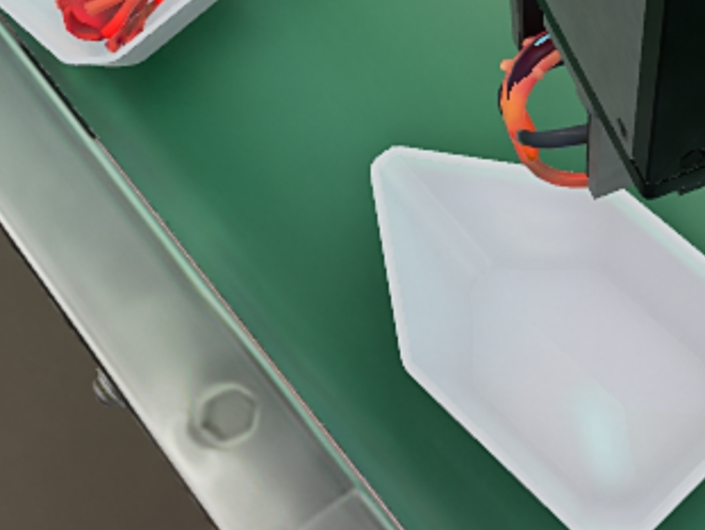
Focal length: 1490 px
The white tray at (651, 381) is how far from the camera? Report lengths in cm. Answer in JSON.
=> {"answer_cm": 42.6}
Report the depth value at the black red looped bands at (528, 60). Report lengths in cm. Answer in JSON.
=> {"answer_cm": 36.6}
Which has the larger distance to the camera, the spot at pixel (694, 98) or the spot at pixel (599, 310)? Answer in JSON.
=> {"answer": "spot at pixel (599, 310)"}
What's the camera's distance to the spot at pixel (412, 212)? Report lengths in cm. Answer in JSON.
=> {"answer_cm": 44.3}
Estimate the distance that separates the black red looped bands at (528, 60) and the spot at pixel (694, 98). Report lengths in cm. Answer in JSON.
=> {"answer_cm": 13.2}
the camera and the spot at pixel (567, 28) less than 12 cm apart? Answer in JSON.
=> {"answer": false}
